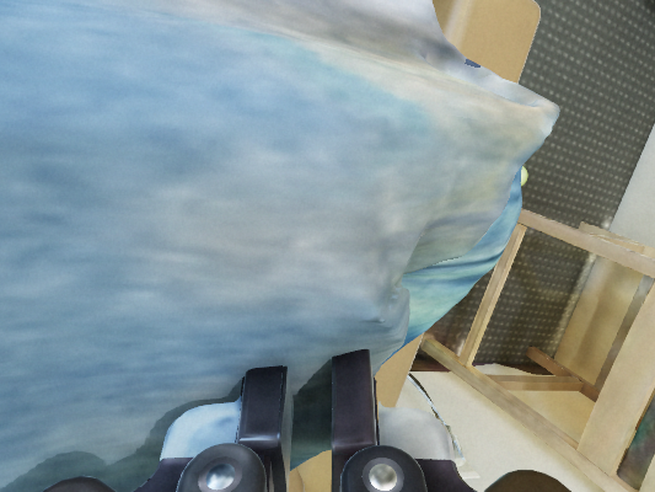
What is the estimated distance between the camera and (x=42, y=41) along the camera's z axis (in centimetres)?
6.8

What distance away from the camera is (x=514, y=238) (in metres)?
1.408

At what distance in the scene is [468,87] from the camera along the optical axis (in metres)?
0.105

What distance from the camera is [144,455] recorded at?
10.5 cm

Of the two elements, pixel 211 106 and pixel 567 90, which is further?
pixel 567 90

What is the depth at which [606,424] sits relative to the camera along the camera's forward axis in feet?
3.764

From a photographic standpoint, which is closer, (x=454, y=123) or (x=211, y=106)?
(x=211, y=106)

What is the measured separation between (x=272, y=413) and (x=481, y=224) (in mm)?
56

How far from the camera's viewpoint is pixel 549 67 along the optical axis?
1.468 metres

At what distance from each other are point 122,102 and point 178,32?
16 millimetres

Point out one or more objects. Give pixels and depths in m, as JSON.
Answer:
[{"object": "wooden seat", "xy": [645, 340], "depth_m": 1.102}]

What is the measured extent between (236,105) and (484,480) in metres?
1.196

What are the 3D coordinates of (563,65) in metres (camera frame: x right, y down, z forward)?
(0.631, -0.482, 1.488)

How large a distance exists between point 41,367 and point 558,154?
1.691 metres

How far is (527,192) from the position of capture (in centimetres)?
159.1

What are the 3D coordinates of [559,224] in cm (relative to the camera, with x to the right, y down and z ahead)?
(54.7, -5.1, 131.0)

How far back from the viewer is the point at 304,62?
0.279 feet

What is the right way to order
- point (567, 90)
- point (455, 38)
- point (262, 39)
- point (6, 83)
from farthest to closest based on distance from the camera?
1. point (567, 90)
2. point (455, 38)
3. point (262, 39)
4. point (6, 83)
